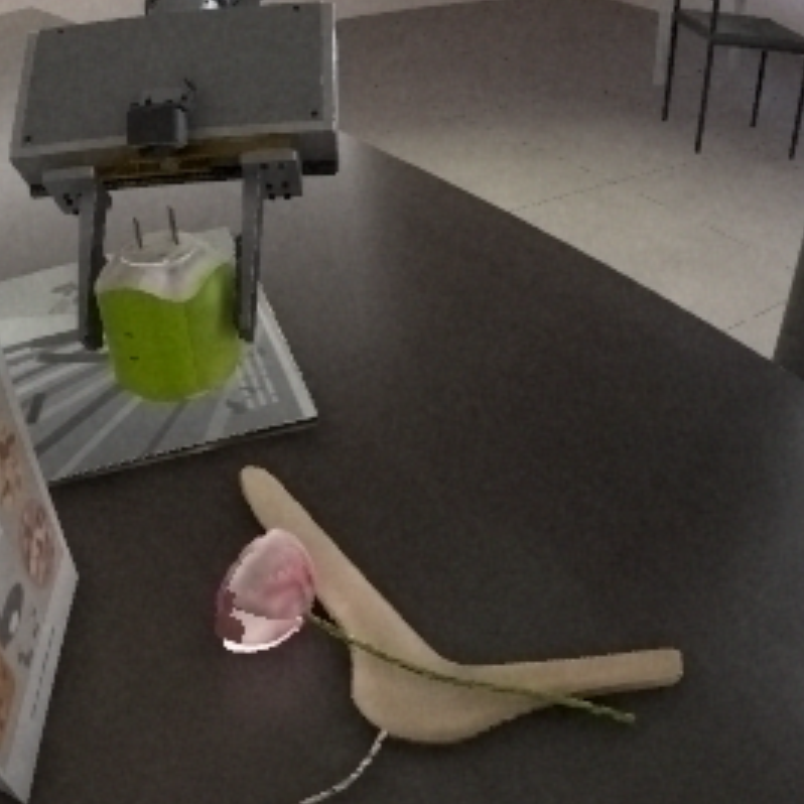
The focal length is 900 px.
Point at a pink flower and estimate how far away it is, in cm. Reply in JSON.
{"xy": [249, 587], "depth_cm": 39.5}
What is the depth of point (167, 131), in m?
0.37
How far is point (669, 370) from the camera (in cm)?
59.5
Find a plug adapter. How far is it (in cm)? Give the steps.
Pixel: (176, 352)
Edge pixels: (153, 232), (187, 401)
Apparent size = sqrt((187 - 153)**2 + (401 - 232)**2) = 172 px
True size ~ 8.1 cm
Distance from the camera = focal length * true size / apparent size = 900 * 8.1 / 172 = 42.4 cm
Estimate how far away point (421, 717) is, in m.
0.39
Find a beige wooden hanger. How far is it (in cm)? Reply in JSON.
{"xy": [645, 669], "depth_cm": 40.0}
